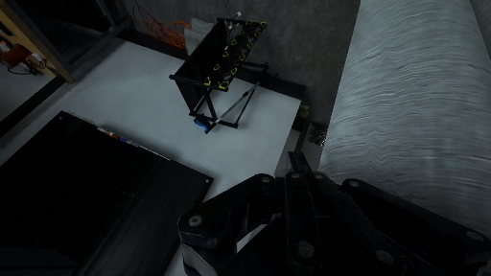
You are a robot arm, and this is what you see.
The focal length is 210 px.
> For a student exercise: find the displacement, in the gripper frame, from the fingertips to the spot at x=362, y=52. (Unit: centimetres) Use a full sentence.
Your fingertips get to the spot at x=362, y=52 if you move the hand 8.7cm to the right, 8.6cm up and 11.1cm forward.
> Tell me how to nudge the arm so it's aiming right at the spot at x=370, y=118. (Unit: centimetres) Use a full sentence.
The planar move that aligns the end effector with the spot at x=370, y=118 is 6.7cm to the right and 3.1cm up.
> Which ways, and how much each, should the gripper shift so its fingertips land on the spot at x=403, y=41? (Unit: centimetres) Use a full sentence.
The end effector reaches the spot at x=403, y=41 with its fingertips after moving 11.1cm to the right, 9.5cm up and 8.1cm forward.
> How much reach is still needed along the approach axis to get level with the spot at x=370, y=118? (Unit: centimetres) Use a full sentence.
Only counting the approach direction, the spot at x=370, y=118 is forward of the fingertip plane by 2.6cm.
